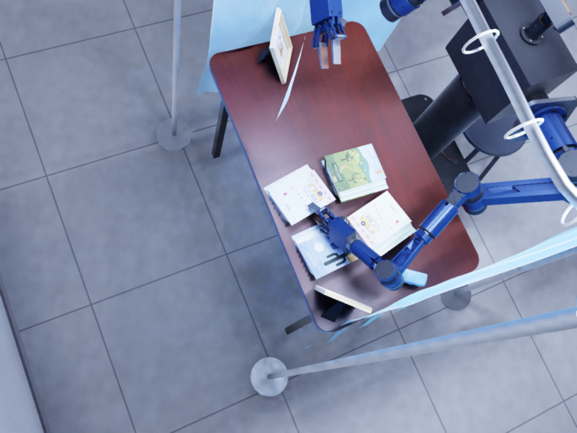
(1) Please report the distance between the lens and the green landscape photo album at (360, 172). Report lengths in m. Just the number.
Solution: 1.91
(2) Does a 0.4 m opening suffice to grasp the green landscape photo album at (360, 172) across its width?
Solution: Yes.
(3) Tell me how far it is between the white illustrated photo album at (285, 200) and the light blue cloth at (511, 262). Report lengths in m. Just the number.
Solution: 0.93
